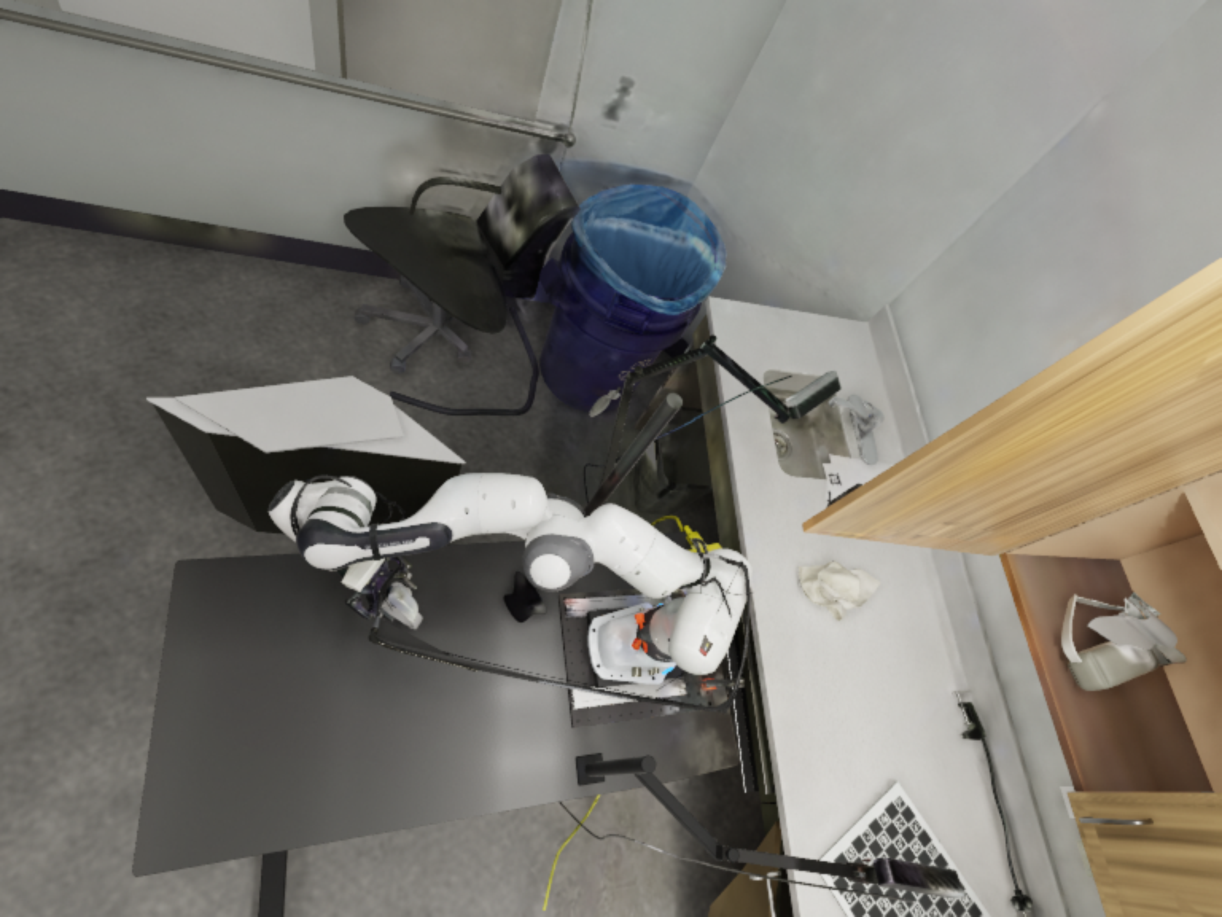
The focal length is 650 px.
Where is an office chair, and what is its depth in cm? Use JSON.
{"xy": [474, 263], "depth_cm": 241.1}
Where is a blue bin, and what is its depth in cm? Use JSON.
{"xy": [611, 311], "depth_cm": 220.5}
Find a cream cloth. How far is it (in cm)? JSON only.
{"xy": [834, 586], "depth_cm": 174.1}
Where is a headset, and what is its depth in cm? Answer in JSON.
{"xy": [1127, 632], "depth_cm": 123.8}
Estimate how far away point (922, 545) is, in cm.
130.7
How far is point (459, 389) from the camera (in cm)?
271.2
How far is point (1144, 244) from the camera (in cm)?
146.2
